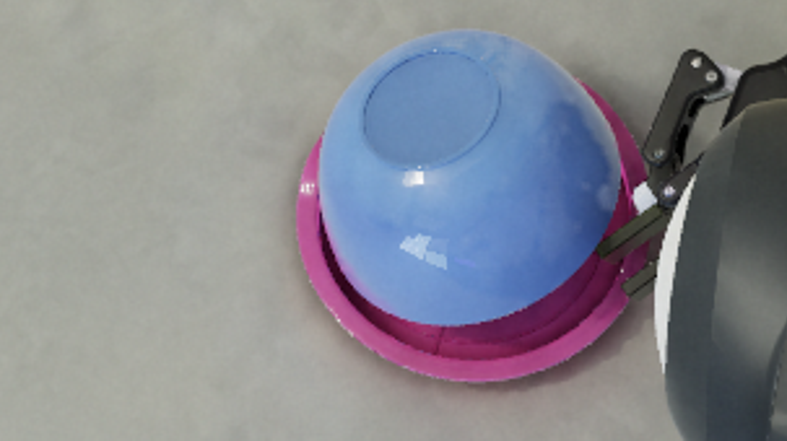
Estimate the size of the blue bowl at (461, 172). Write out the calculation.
Actual size ≈ 14.2 cm
Opposite edges: (329, 242), (597, 109)
Size in pixels = sqrt((597 - 329)^2 + (242 - 109)^2) = 299 px
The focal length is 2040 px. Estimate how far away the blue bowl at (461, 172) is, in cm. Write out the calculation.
Distance = focal length * actual size / size in pixels = 2040 * 14.2 / 299 = 96.9 cm
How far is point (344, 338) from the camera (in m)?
1.000
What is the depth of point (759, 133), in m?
0.498
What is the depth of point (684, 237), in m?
0.494
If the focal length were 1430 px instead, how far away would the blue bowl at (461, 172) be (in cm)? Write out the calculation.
Distance = focal length * actual size / size in pixels = 1430 * 14.2 / 299 = 67.9 cm
